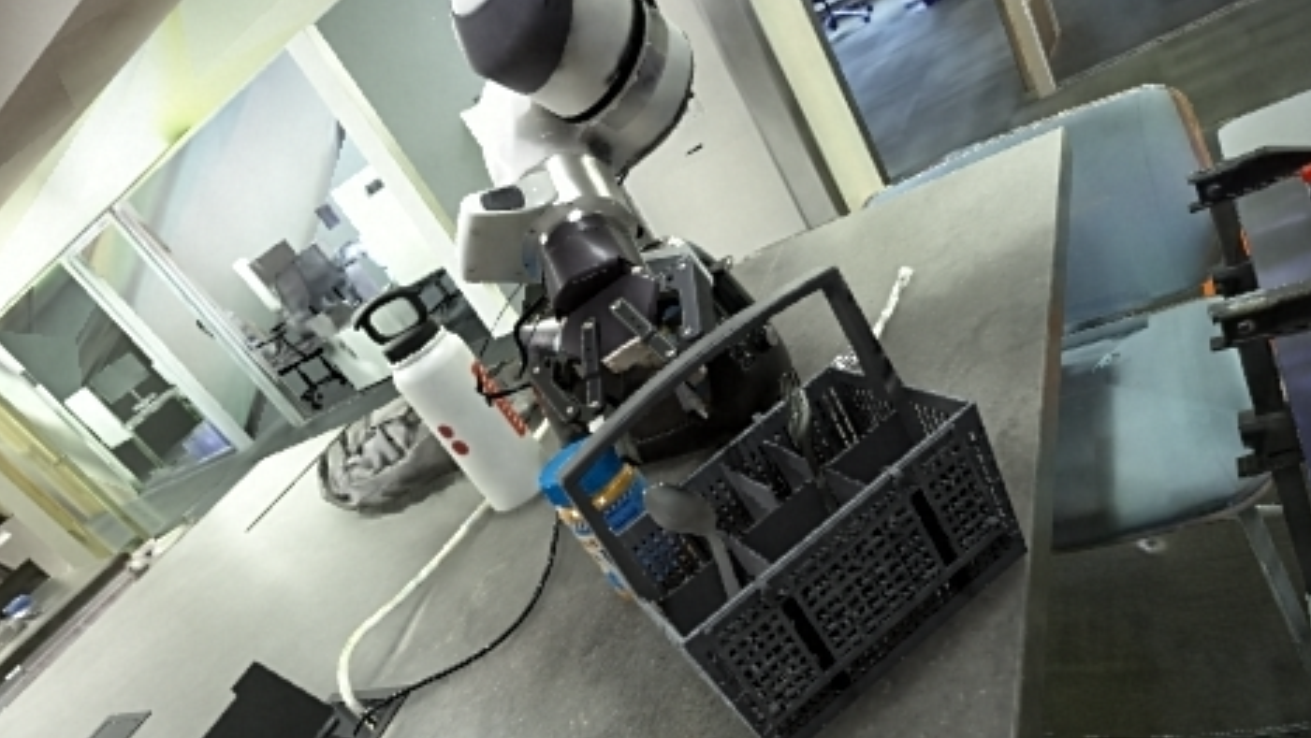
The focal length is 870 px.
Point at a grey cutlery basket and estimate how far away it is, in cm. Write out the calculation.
Location: (846, 635)
Edge pixels: (679, 356), (924, 639)
Apparent span = sqrt((924 - 679)^2 + (639 - 356)^2) = 374 px
Physical span: about 22.7 cm
Distance from the camera = focal length * physical span / apparent span = 870 * 22.7 / 374 = 52.8 cm
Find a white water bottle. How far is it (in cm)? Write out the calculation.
Location: (489, 455)
Edge pixels: (419, 350), (533, 497)
Apparent span = sqrt((533 - 419)^2 + (497 - 350)^2) = 186 px
Physical span: about 21.0 cm
Distance from the camera = focal length * physical span / apparent span = 870 * 21.0 / 186 = 98.2 cm
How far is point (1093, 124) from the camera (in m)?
1.204
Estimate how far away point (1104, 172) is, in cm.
121.8
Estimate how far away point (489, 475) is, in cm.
100.4
